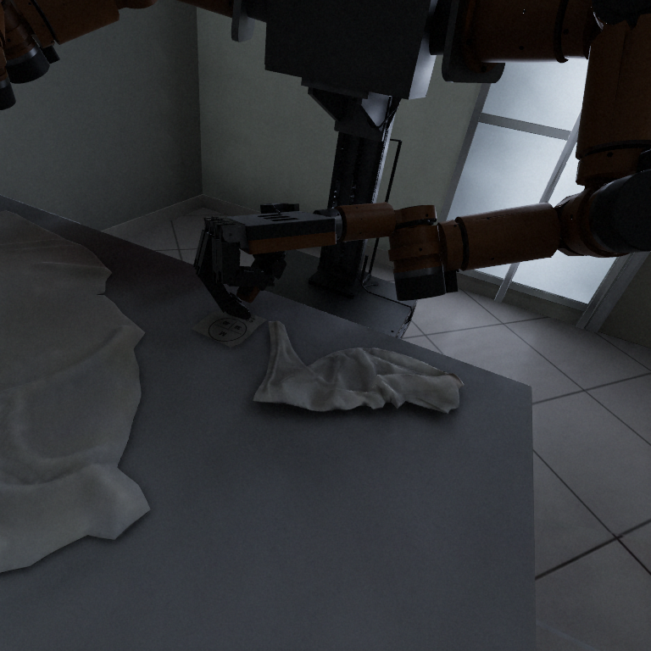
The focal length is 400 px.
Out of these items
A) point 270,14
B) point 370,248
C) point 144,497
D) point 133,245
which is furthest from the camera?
point 370,248

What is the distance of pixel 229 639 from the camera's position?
0.293 meters

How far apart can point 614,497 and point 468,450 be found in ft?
4.087

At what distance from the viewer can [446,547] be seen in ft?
1.219

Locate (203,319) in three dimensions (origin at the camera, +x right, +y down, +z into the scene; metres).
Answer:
(-0.179, -0.008, 0.592)

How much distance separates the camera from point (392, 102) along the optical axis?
3.338 feet

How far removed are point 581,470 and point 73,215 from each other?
243.6cm

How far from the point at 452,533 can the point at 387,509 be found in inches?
2.49

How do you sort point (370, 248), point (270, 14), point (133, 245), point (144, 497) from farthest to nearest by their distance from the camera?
point (370, 248) → point (270, 14) → point (133, 245) → point (144, 497)

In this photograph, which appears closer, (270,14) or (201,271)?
(201,271)

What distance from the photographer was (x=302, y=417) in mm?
473

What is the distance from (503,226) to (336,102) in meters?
0.636

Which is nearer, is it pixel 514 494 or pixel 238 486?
pixel 238 486

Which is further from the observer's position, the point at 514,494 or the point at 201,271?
the point at 201,271

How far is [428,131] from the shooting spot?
207.3cm

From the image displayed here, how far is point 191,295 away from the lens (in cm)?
64.7

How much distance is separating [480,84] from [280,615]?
2.218 m

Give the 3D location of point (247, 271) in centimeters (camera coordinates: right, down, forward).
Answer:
(-9.5, -6.6, 49.0)

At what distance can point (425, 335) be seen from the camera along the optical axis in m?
1.949

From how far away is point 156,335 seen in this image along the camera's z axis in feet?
1.822

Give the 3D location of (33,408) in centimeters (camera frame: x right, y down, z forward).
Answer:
(-30.7, 8.8, 42.4)

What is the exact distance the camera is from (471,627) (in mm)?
321

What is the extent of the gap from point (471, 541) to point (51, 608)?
34.8 centimetres
